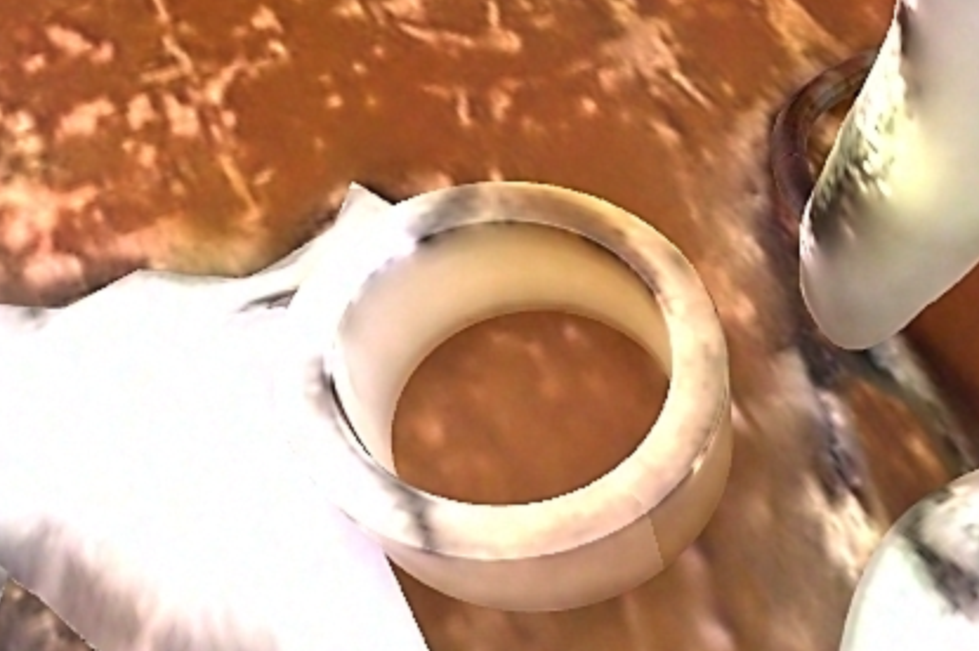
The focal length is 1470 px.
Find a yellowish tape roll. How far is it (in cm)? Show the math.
Location: (628, 265)
Edge pixels: (356, 227), (681, 552)
Size in pixels = √((681 − 356)² + (552 − 227)²) = 460 px
Real size ≈ 8.4 cm
Distance = focal length × real size / size in pixels = 1470 × 8.4 / 460 = 26.8 cm
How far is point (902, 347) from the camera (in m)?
0.312
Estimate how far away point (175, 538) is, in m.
0.261
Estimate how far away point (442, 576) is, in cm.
25.3
